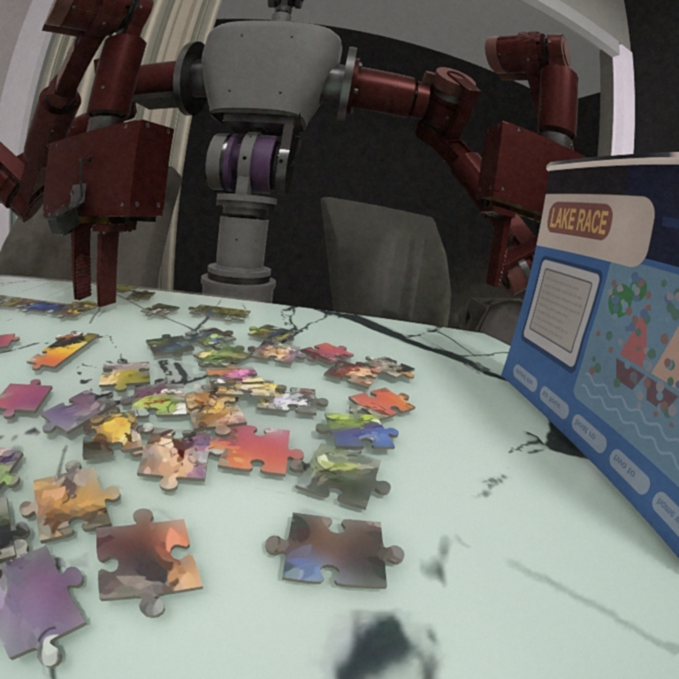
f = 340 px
**Question:** From the camera's point of view, which is nearer: the spot at pixel [240, 28] or the spot at pixel [135, 21]?
**Answer:** The spot at pixel [135, 21] is closest.

**Question:** How far is the spot at pixel [130, 203] from me, looking through this camera (centimeters)? A rough figure will do.
**Answer:** That's 23 cm.

**Question:** Where along the depth axis is the spot at pixel [289, 89], counting from the camera (centimeters)? A rough figure will do.
**Answer:** Roughly 50 cm from the viewpoint.

**Question:** Please give distance of the spot at pixel [668, 157] from the spot at pixel [289, 89]. Use centimeters. A rough figure will do.
**Answer:** It's about 60 cm.

**Question:** What's the camera depth reading for the spot at pixel [180, 177] (centimeters)? A rough figure will do.
**Answer:** 89 cm or so.

**Question:** The spot at pixel [135, 21] and the spot at pixel [240, 28]: distance (centimeters)? A rough figure will do.
**Answer:** I get 38 cm.

